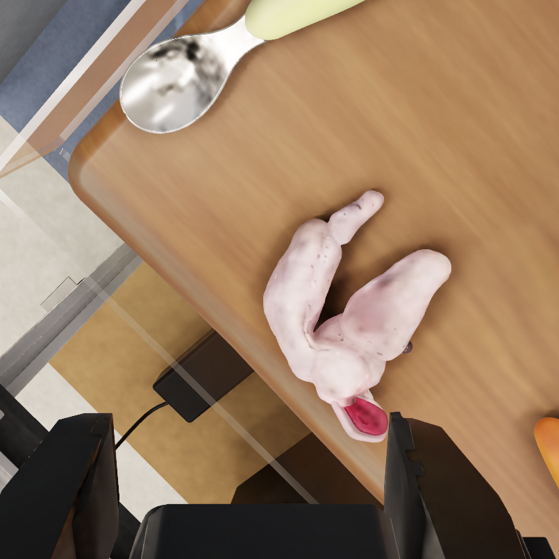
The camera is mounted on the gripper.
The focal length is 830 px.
The spoon at (186, 61) sits 0.265m from the camera.
The image puts point (9, 362) at a depth of 0.444m.
From the viewpoint of this photo, point (287, 534) is 0.090m away.
